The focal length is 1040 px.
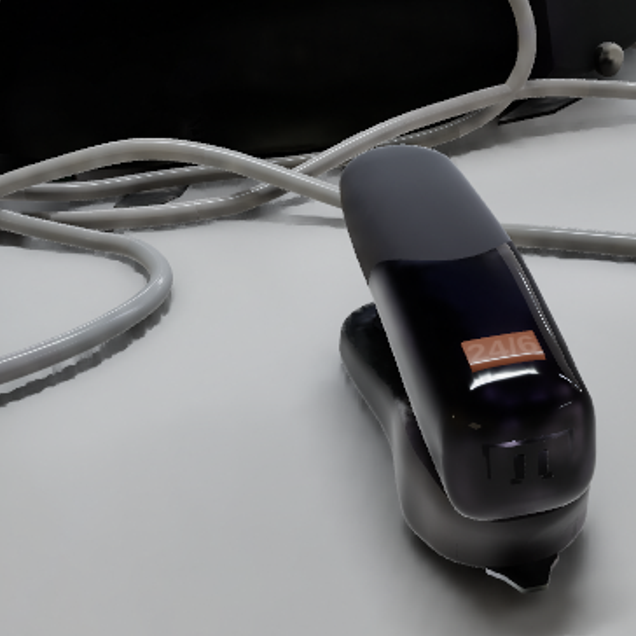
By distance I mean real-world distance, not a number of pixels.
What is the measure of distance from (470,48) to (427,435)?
35.1cm

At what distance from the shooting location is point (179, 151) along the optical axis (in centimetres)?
42.8

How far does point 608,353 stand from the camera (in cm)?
29.1

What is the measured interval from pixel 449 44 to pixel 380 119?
0.187ft

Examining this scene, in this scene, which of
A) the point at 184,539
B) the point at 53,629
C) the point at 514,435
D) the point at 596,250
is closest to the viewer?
the point at 514,435

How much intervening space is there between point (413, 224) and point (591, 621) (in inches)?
3.68

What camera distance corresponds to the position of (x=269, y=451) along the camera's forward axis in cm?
26.6

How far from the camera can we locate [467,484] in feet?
0.634

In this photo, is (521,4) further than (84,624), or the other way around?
(521,4)

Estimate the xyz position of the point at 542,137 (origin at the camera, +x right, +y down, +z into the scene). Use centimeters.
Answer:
(10.4, -8.4, 48.1)

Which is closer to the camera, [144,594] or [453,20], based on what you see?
[144,594]

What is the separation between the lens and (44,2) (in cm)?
51.9

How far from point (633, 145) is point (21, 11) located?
11.87 inches

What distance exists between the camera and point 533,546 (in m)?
0.208

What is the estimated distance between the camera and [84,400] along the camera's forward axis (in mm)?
302

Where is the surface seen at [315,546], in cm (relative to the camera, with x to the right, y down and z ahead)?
(-0.1, 5.1, 22.9)

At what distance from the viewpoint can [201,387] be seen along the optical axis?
302 millimetres
